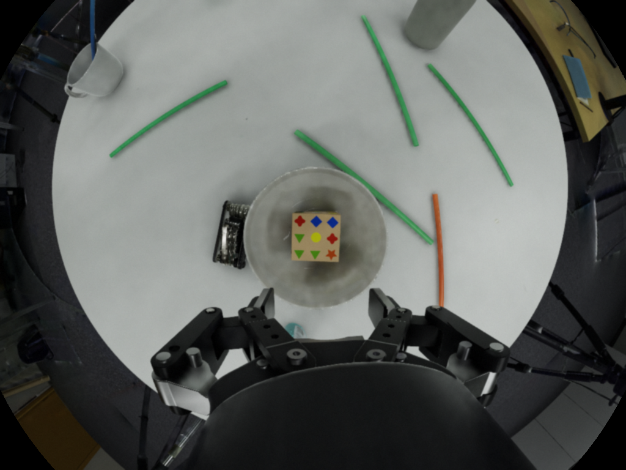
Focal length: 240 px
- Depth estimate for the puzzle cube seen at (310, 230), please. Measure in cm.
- That's 26.3 cm.
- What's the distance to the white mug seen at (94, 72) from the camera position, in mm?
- The camera is 214 mm from the white mug seen at (94, 72).
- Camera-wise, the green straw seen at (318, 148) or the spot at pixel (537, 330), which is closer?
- The green straw seen at (318, 148).
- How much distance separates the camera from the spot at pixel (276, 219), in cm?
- 30.4 cm, roughly.
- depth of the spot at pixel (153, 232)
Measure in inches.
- Roughly 12.9 in from the viewpoint.
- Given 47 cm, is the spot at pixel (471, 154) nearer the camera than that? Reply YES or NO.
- YES.
